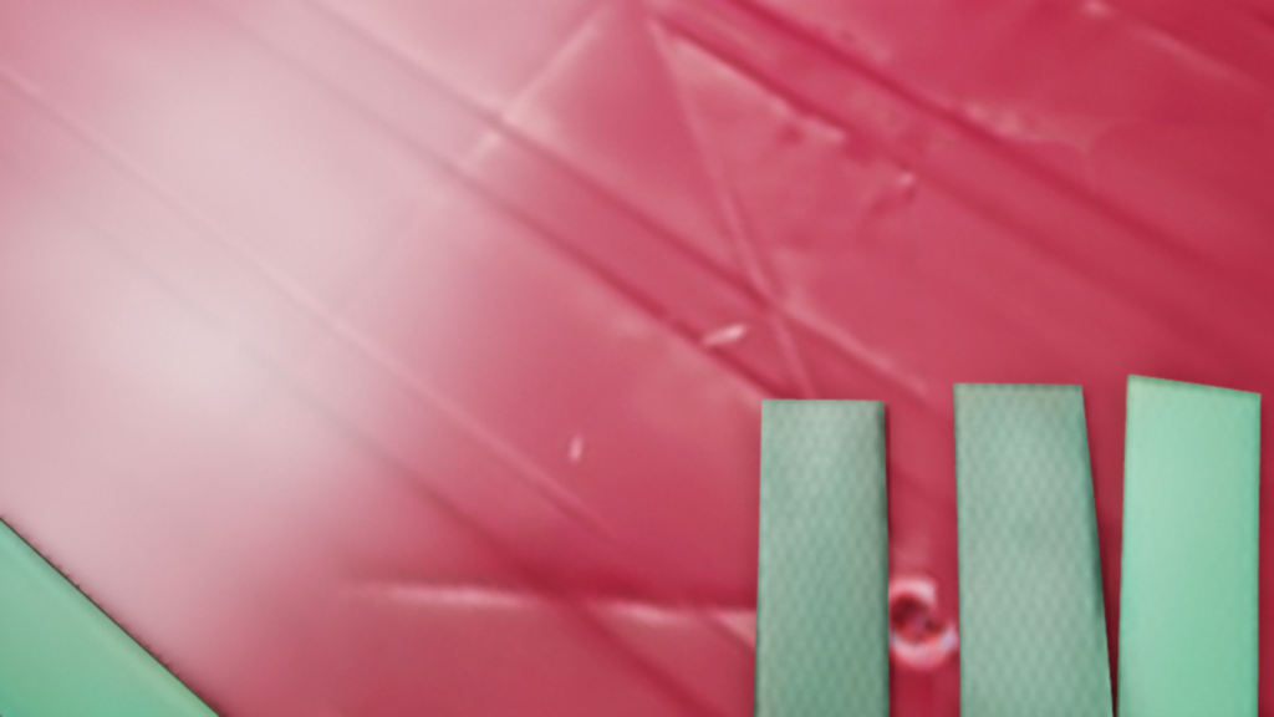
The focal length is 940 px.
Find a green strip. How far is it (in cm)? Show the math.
Location: (845, 452)
Opposite edges: (759, 558), (888, 558)
Span in pixels = 888 - 759 = 129 px
True span ≈ 1.6 cm
Distance from the camera = focal length * true span / span in pixels = 940 * 1.6 / 129 = 11.7 cm
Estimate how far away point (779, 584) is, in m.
0.118
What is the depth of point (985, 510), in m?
0.119
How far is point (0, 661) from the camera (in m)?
0.122
